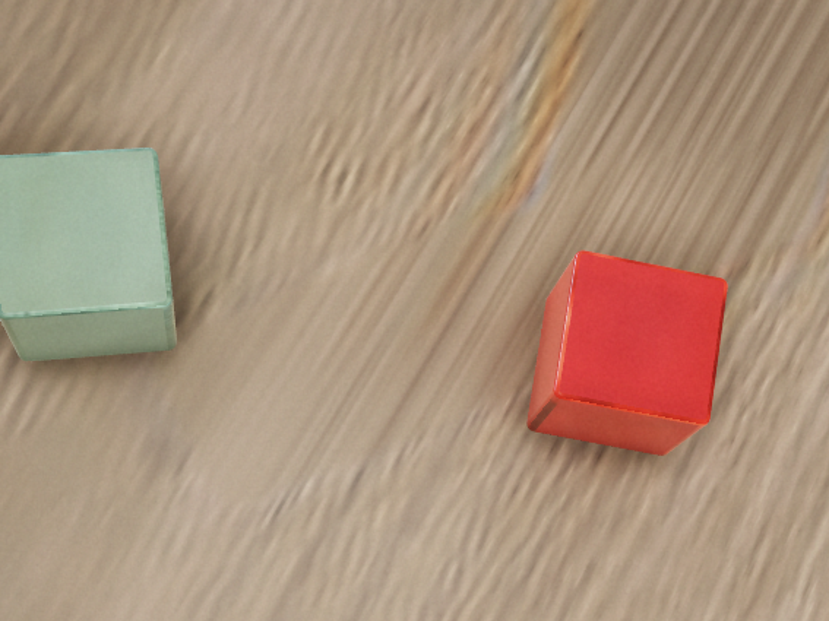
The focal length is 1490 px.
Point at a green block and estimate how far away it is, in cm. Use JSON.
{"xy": [50, 287], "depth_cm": 25.5}
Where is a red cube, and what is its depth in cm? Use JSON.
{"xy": [632, 363], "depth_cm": 27.4}
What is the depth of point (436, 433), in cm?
29.3
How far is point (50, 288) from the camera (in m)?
0.26
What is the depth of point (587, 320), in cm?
27.4
